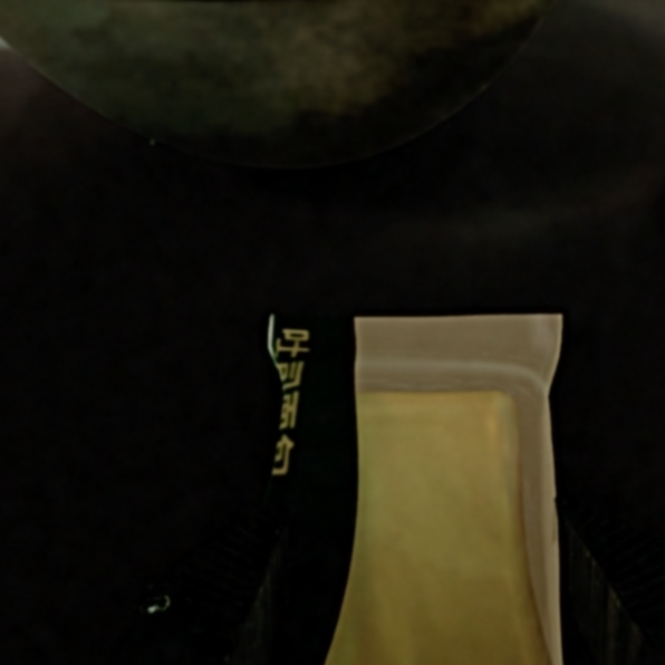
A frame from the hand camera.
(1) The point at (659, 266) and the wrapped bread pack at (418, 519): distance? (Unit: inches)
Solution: Just about 7.4 inches.
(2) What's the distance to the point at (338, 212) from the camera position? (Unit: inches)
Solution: The point at (338, 212) sits about 11.1 inches away.
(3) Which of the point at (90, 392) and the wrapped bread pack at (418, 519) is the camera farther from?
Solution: The point at (90, 392).
